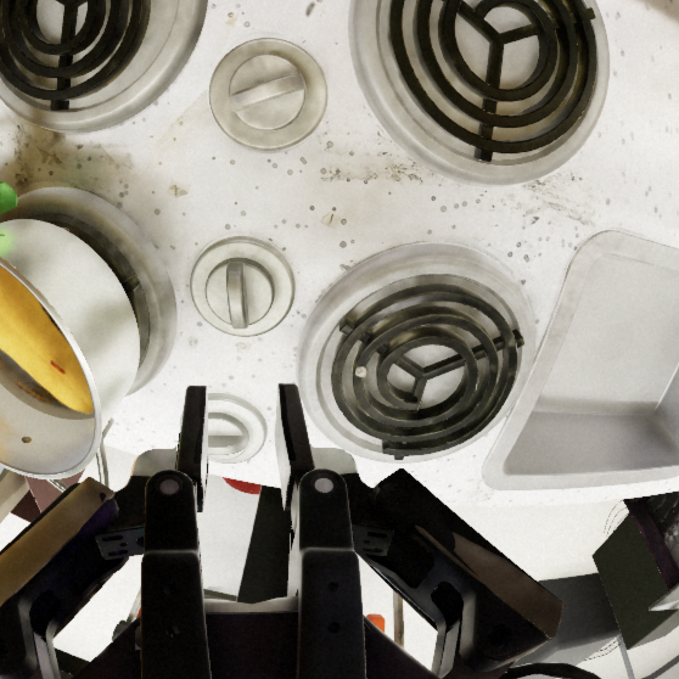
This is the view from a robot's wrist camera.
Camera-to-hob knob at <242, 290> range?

19.6 centimetres

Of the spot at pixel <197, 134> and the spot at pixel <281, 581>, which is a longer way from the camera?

the spot at pixel <281, 581>

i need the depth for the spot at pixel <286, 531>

58.0 centimetres

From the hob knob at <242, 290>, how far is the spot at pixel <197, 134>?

7.7 centimetres

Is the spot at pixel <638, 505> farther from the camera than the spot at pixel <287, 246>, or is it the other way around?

the spot at pixel <638, 505>

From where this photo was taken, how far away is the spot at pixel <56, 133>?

16.9 centimetres

